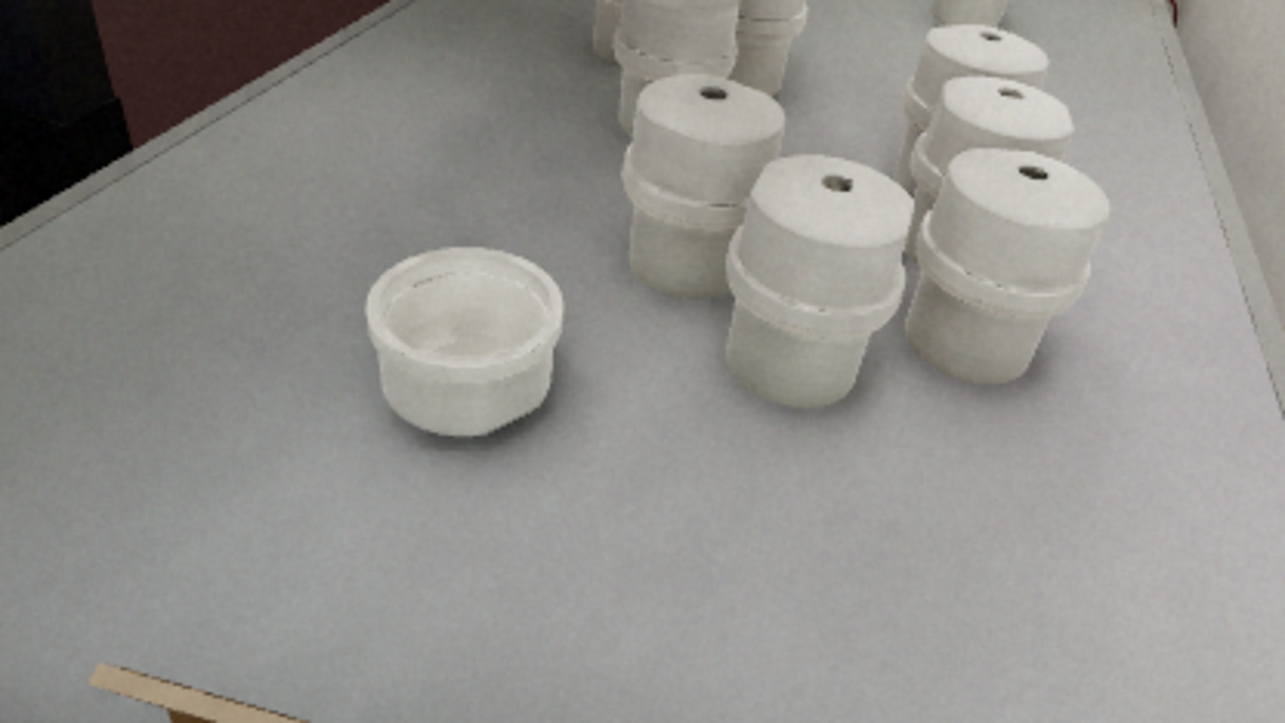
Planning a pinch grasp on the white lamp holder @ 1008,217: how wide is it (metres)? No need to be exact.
0.04 m
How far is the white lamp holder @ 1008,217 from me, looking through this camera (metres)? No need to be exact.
0.26 m
